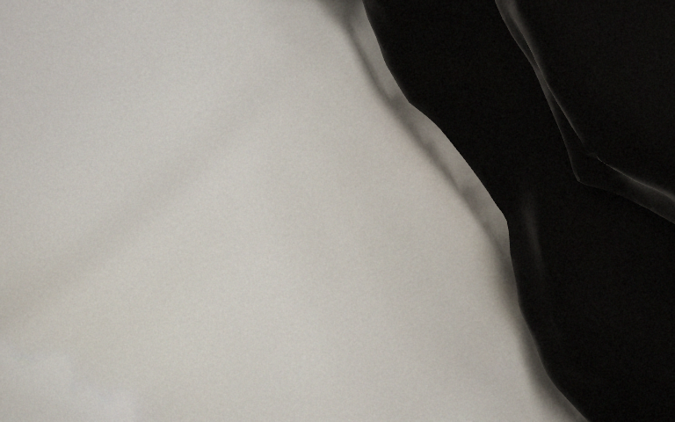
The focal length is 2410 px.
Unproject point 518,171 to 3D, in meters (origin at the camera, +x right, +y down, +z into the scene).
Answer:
(0.105, -0.023, 1.389)

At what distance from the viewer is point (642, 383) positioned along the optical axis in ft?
4.418

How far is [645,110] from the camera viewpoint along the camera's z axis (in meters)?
1.225

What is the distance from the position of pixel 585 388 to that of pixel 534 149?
13.9 centimetres

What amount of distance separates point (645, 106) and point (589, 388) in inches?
8.54

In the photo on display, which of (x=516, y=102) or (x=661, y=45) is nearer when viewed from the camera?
(x=661, y=45)

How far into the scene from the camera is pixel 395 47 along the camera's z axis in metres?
1.403

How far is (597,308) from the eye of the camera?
1344 mm

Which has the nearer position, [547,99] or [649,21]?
[649,21]

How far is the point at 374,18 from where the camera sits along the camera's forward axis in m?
1.406

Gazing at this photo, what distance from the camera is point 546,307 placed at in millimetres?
1367

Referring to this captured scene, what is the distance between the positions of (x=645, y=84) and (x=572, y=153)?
11.3cm

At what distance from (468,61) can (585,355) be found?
0.182m

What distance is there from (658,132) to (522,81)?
0.162 metres

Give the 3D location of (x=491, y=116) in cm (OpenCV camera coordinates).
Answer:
(8.9, -5.5, 139.3)

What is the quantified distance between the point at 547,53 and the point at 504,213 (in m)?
0.183

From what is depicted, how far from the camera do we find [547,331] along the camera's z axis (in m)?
1.375

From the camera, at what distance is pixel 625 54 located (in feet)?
4.025

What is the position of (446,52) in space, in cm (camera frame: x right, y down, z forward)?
(6.3, -9.1, 138.7)

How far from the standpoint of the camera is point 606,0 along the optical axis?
1231 millimetres
